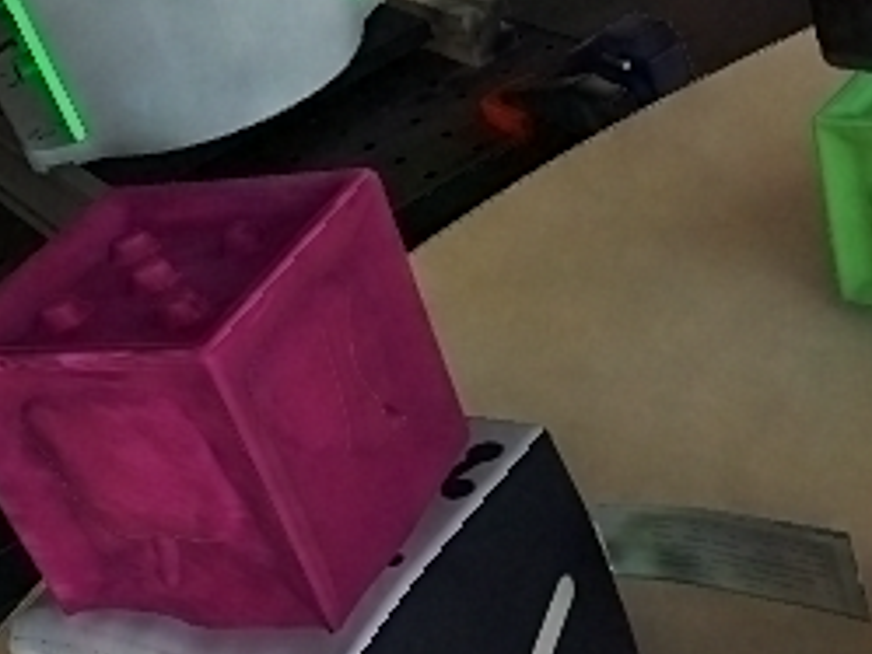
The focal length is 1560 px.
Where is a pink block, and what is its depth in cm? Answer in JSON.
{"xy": [173, 431], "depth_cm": 22.3}
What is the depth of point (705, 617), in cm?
34.1
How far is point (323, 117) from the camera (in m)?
0.730
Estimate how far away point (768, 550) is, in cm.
29.2
